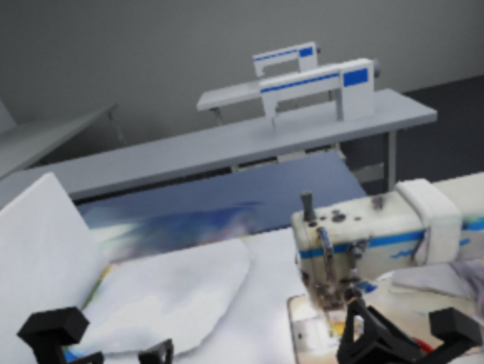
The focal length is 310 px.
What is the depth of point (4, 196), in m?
1.479
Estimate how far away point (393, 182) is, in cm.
170.8
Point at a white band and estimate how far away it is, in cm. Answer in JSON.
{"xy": [439, 226], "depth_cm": 37.5}
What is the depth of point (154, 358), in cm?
30.6
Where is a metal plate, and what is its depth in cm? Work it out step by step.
Location: (307, 346)
Endpoints: (305, 322), (312, 355)
Size in the image = √((312 - 305)² + (355 - 322)²) = 34 px
Real size ≈ 6.0 cm
Depth = focal length · real size / size in the image = 310 · 6.0 / 34 = 54.7 cm
